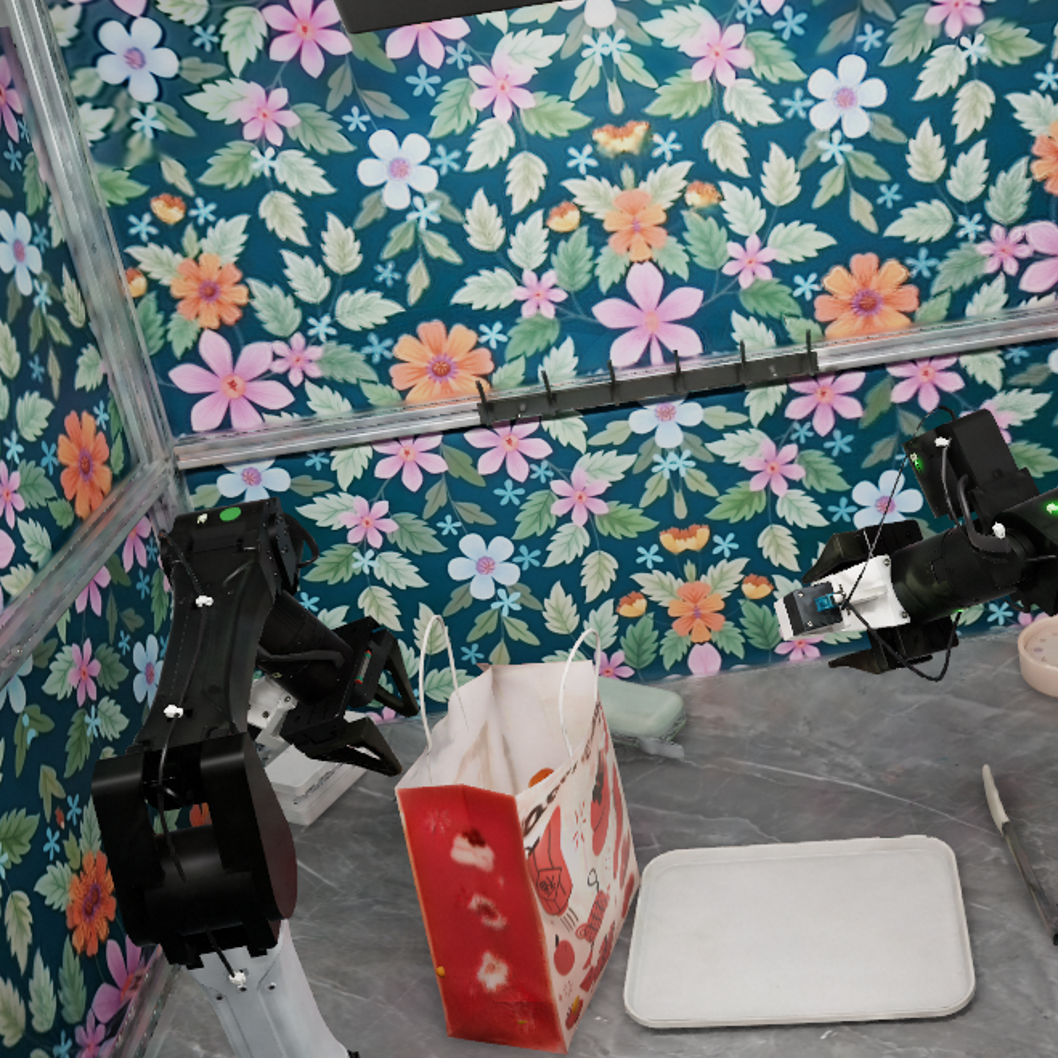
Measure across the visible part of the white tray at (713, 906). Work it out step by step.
True size ≈ 30.9 cm
Edges: (631, 940), (966, 923)
Size in pixels = √((966 − 631)² + (940 − 923)²) = 335 px
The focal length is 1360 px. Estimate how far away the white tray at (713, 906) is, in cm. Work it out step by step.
Depth = focal length × true size ÷ size in pixels = 1360 × 30.9 ÷ 335 = 125.4 cm
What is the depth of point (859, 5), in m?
1.461
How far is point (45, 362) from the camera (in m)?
1.415
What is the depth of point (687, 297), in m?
1.573
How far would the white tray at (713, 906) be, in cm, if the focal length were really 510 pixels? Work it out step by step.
Depth = focal length × true size ÷ size in pixels = 510 × 30.9 ÷ 335 = 47.0 cm
